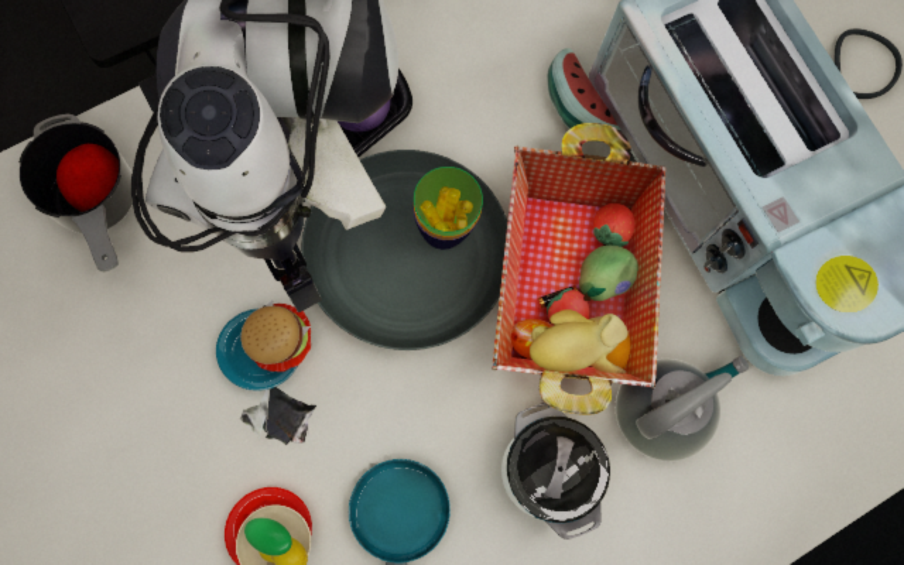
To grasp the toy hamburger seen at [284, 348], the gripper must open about 80mm.
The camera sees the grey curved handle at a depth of 958mm.
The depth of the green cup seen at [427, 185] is 1020mm.
